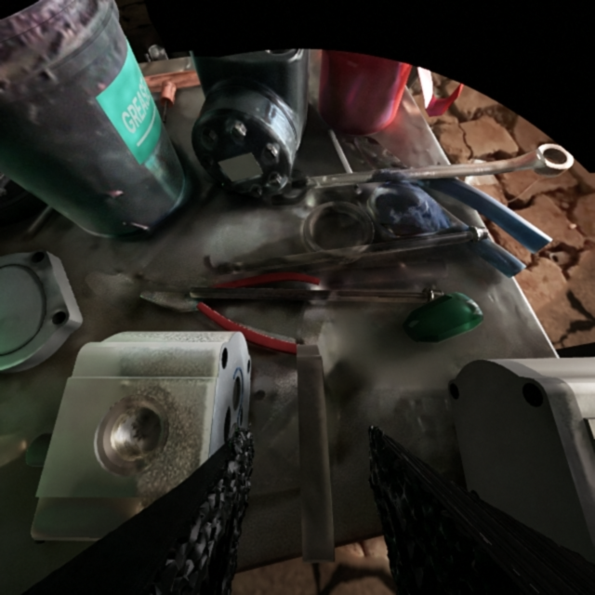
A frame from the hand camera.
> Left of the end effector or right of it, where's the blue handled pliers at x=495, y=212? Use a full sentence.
With the gripper as reference, the blue handled pliers at x=495, y=212 sit to the right.
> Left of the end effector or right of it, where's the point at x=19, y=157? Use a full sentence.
With the gripper as reference, the point at x=19, y=157 sits to the left.
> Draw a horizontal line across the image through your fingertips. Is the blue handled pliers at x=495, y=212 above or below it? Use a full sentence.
In the image, the blue handled pliers at x=495, y=212 is above the fingertips.
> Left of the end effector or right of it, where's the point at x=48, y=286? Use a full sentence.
With the gripper as reference, the point at x=48, y=286 sits to the left.
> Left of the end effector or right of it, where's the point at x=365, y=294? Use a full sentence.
With the gripper as reference, the point at x=365, y=294 sits to the right.
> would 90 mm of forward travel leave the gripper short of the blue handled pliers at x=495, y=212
yep
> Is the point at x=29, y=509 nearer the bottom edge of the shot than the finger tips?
Yep.
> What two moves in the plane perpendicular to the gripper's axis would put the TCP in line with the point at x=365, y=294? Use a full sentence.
The sideways and vertical offset from the gripper's axis to the point at x=365, y=294 is 50 mm right and 29 mm up.
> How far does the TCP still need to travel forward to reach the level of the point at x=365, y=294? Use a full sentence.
In the gripper's forward direction, the gap from the tips to the point at x=365, y=294 measures 122 mm.
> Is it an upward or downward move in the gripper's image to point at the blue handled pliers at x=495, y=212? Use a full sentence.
Going by the hand-eye camera, the hand must shift toward the blue handled pliers at x=495, y=212 up.
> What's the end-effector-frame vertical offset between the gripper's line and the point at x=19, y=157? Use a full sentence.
On the wrist cam picture, the point at x=19, y=157 is away from where the fingers aim, vertically, by 118 mm up.
